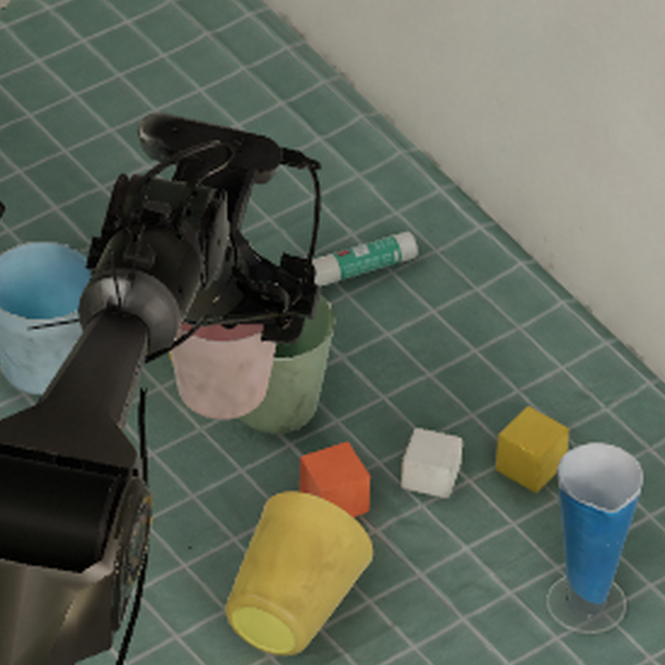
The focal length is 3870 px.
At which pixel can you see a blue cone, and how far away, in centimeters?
(598, 496), 246.0 centimeters

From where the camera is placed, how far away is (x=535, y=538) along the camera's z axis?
2.54m

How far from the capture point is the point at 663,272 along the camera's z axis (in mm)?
2602

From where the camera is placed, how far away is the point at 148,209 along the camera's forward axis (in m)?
2.18

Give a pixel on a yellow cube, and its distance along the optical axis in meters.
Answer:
(530, 441), 2.557 meters

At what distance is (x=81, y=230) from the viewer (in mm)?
2740

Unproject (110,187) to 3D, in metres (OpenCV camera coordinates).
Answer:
(-0.159, -0.104, 2.774)

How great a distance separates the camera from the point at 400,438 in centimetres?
260.4

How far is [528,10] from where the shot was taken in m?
2.62

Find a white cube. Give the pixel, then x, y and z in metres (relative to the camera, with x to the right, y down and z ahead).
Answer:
[436,463], at (0.068, 0.086, 2.551)

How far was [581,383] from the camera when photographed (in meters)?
2.65

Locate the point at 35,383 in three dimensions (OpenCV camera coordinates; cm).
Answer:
(-19.9, 3.4, 260.8)

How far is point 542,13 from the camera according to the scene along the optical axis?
2601 mm

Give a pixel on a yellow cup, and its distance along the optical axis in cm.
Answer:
[279,586], 242.8 cm
